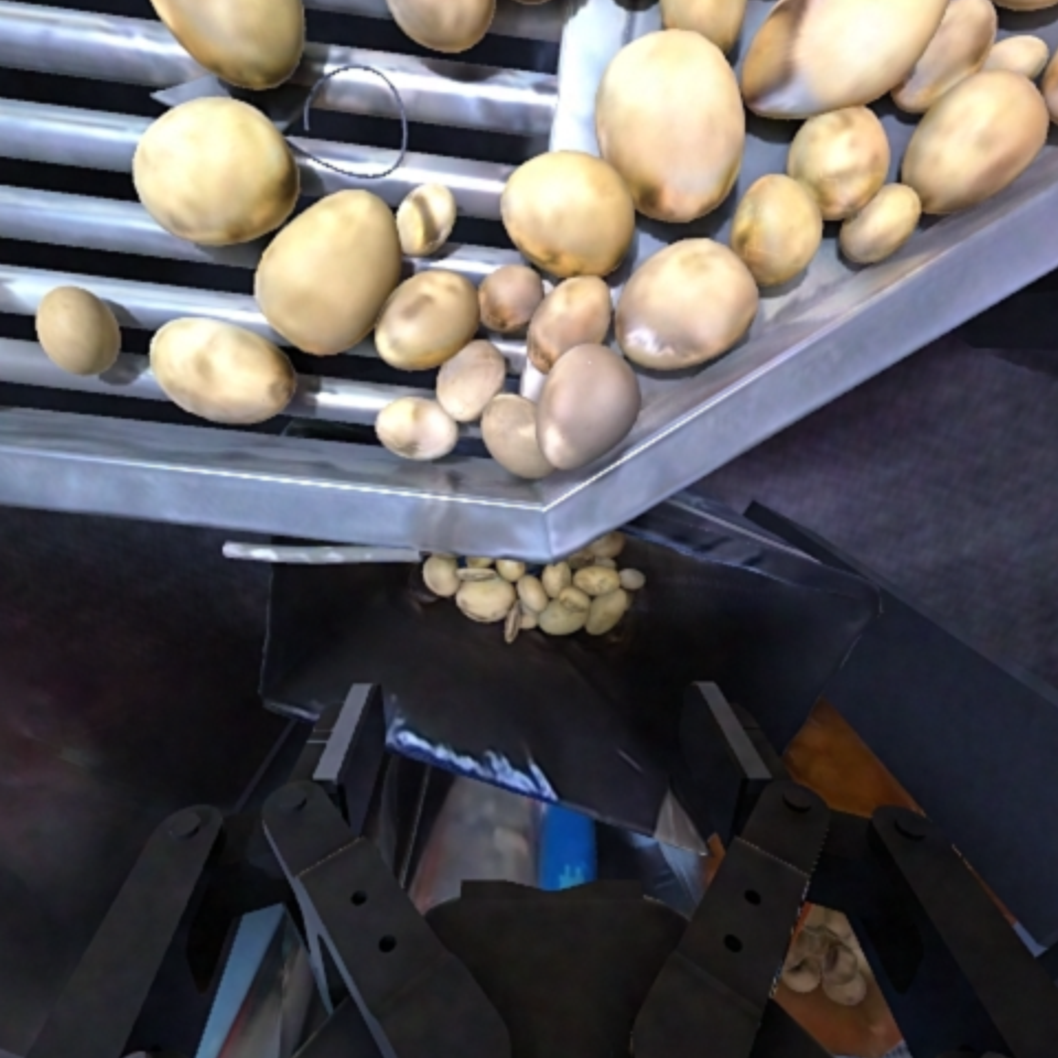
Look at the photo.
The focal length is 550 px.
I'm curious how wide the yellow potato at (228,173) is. 5.9 cm.
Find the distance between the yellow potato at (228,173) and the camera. 19.3 cm.
